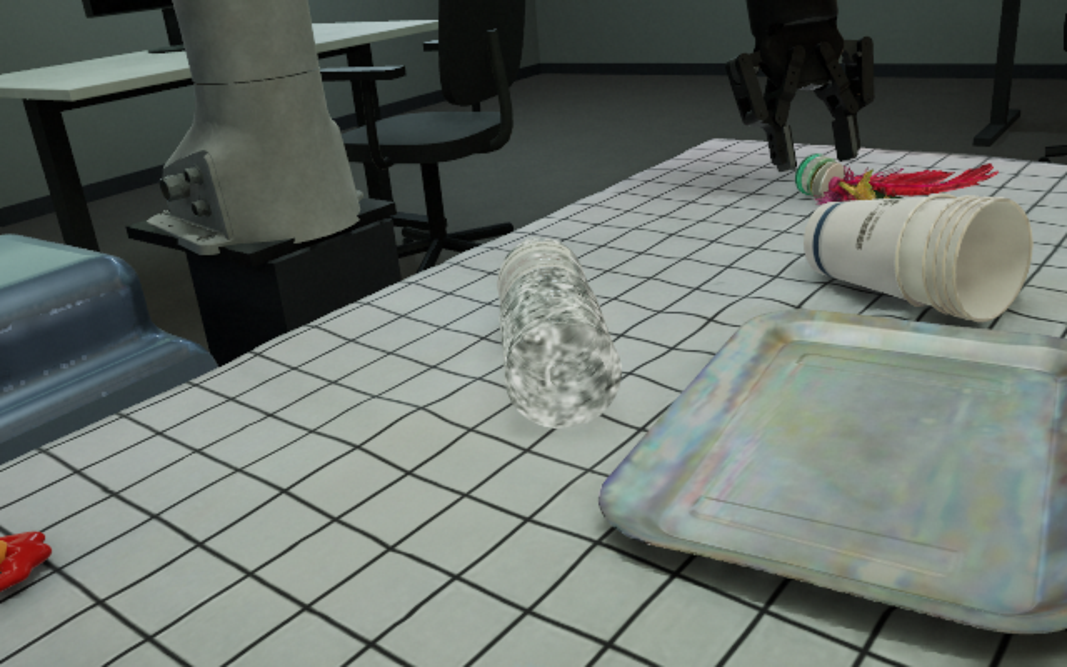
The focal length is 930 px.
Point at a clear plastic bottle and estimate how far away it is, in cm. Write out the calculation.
Position in the image: (534, 297)
Edges: (500, 337), (606, 328)
Span in the image = sqrt((606 - 500)**2 + (337 - 328)**2) = 106 px
Real span ~ 5.9 cm
Depth = focal length * real span / span in the image = 930 * 5.9 / 106 = 51.8 cm
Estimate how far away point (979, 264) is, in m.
0.597
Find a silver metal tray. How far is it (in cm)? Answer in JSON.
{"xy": [851, 494], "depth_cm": 40.7}
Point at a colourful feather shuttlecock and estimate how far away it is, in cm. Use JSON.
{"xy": [826, 170], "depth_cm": 81.9}
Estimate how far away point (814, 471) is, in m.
0.426
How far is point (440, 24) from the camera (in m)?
2.424
